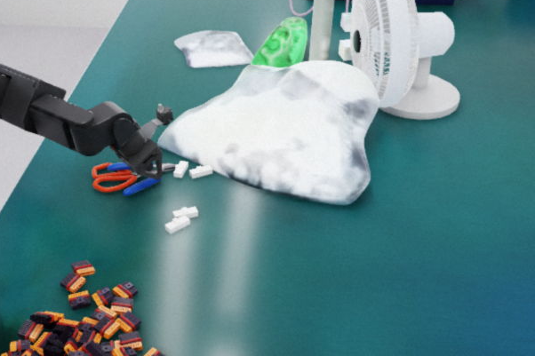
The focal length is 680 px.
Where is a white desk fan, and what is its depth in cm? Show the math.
Position in the image: (423, 32)
Edges: (351, 47), (454, 39)
Size in the image = √((454 - 351)² + (47 - 39)²) = 103 px
Actual size ≈ 23.5 cm
Depth = focal length × actual size / size in the image = 680 × 23.5 / 103 = 155.1 cm
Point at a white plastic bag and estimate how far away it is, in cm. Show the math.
Position in the image: (287, 132)
Edges: (185, 111), (364, 137)
Size in the image = √((364 - 185)² + (137 - 111)²) = 181 px
Actual size ≈ 41.4 cm
Depth = focal length × actual size / size in the image = 680 × 41.4 / 181 = 155.5 cm
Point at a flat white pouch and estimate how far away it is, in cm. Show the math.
Position in the image: (215, 52)
Edges: (181, 50), (246, 46)
Size in the image = √((246 - 181)² + (50 - 46)²) = 65 px
Actual size ≈ 18.8 cm
Depth = focal length × actual size / size in the image = 680 × 18.8 / 65 = 196.7 cm
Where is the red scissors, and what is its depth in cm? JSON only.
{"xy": [118, 177], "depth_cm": 145.8}
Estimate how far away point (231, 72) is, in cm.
187.0
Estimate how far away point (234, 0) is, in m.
2.31
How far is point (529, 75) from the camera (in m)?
1.81
